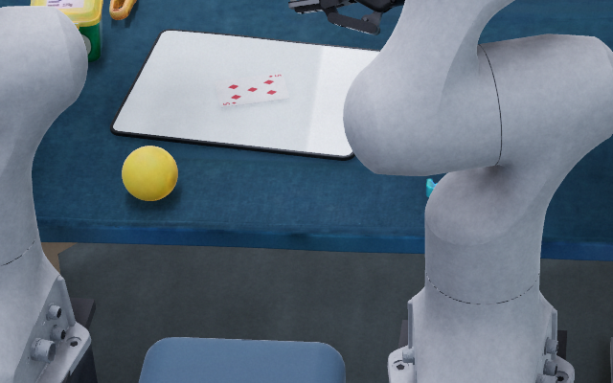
Query: Could you tell me whether the yellow ball would fit into a gap 0.2 m wide?
Result: Yes.
Query: Where along the depth axis is the white board, counting from the camera? Answer in a sentence.
Result: Relative to the camera, the white board sits at a depth of 2.24 m.
